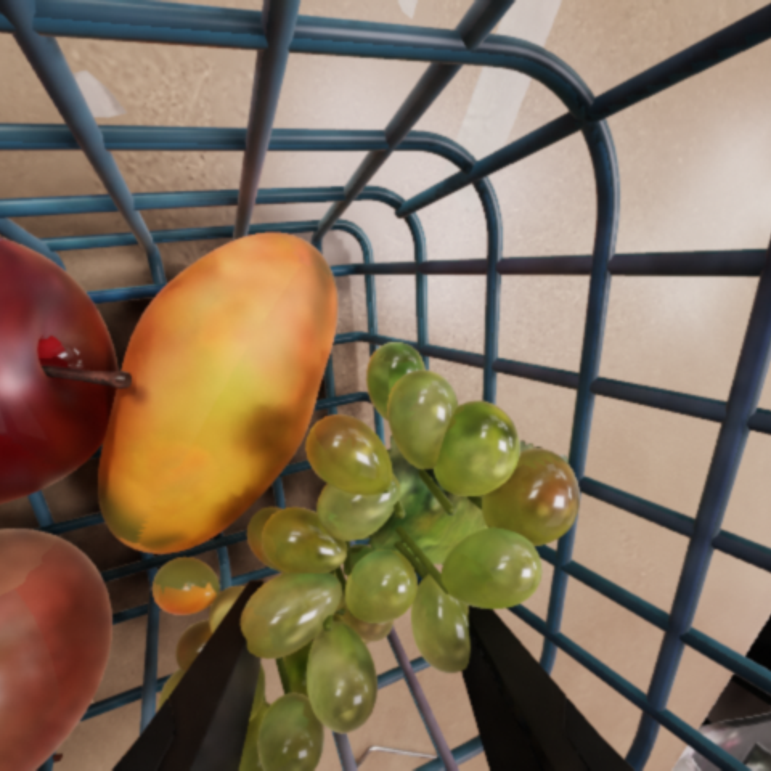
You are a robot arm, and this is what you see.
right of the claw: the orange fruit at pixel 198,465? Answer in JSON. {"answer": false}
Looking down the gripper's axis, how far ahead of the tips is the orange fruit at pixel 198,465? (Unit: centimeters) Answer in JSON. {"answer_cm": 1.0}
